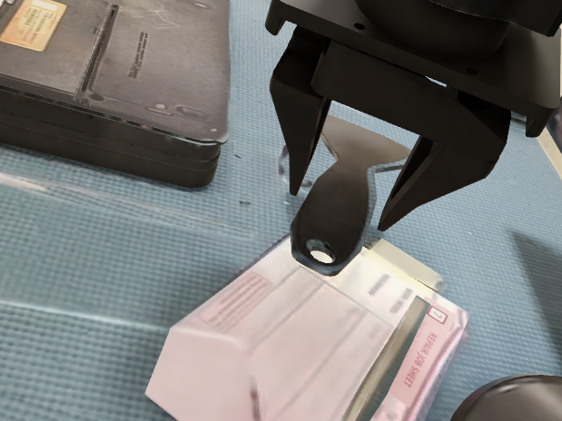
how far away is point x=527, y=99 from the camera in this shot
A. 16 cm
B. 24 cm
B
how far away is the black plastic scraper near x=332, y=194 from the camera in this shot
A. 49 cm
B. 34 cm
C. 23 cm
D. 16 cm
B
how far away is point x=297, y=258 from the camera in this shot
A. 15 cm
B. 114 cm
C. 58 cm
D. 29 cm
D
how far away is point x=123, y=9 from the camera in this shot
A. 48 cm
B. 101 cm
A
